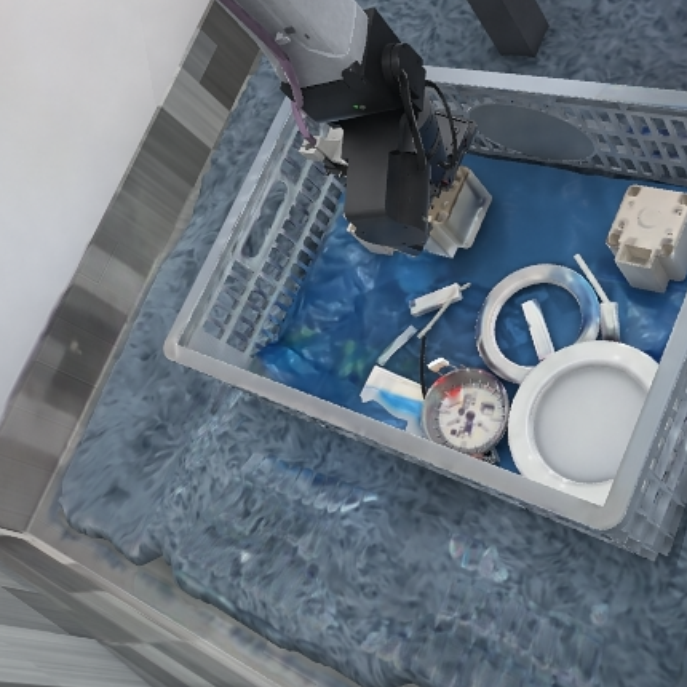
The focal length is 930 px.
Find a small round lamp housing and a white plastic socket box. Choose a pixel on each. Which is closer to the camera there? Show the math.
Small round lamp housing: pixel (465, 393), depth ≈ 88.6 cm
White plastic socket box: pixel (671, 221), depth ≈ 79.4 cm
Comparison: 79.4 < 88.6
Closer to the camera: white plastic socket box
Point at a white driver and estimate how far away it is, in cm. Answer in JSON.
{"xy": [536, 317], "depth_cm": 88.0}
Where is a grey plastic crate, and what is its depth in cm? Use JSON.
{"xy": [534, 131], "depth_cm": 89.2}
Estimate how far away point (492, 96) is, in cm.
86.0
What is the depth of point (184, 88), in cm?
118.7
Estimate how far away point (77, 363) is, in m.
1.150
